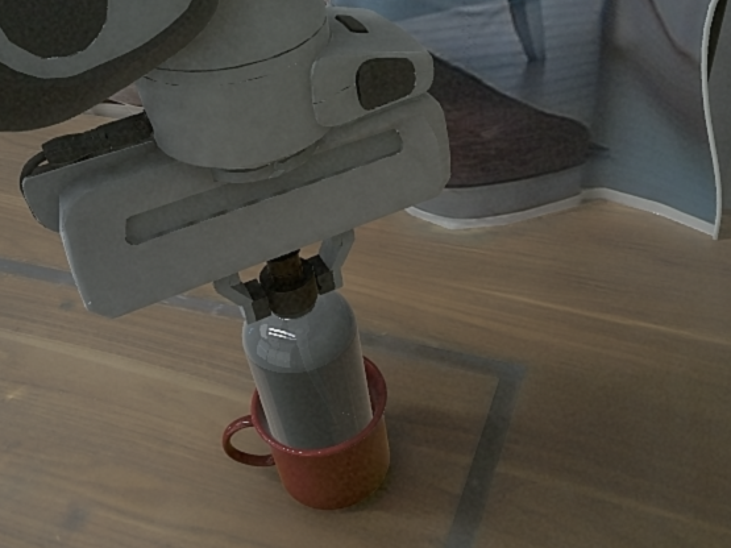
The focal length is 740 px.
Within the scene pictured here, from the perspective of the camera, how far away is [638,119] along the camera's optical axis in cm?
65.0

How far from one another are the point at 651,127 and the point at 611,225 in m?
0.109

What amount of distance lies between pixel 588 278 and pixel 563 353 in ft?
0.312

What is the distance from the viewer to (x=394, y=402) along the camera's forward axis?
0.586 metres

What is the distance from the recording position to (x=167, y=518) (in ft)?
1.758

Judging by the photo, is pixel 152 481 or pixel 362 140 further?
pixel 152 481

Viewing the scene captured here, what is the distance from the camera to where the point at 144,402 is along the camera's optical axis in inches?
24.28

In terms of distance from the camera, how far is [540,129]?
0.659 m

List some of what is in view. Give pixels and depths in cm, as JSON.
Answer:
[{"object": "red cup", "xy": [356, 478], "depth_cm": 50.2}]

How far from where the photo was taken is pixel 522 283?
2.186ft

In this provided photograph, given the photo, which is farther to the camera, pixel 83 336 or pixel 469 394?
pixel 83 336

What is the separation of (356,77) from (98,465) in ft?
1.295

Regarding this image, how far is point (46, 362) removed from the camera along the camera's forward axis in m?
0.663

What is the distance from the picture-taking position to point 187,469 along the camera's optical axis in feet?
1.850

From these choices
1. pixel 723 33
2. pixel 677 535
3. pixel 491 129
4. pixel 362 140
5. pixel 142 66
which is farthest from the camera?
pixel 723 33

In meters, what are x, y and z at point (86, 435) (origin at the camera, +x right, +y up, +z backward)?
(-0.219, -0.127, -0.599)

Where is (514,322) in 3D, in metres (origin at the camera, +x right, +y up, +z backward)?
(0.130, -0.042, -0.633)

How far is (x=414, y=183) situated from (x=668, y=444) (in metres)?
0.292
